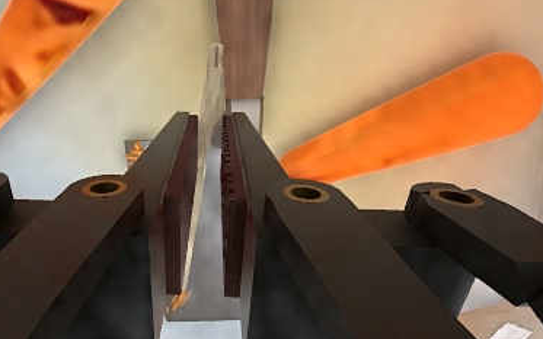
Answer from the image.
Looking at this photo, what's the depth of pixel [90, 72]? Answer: 197 mm
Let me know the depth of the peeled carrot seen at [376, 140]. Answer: 223 mm
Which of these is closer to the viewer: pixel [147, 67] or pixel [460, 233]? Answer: pixel [460, 233]
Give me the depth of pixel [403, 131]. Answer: 221 mm
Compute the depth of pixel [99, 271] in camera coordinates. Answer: 33 mm
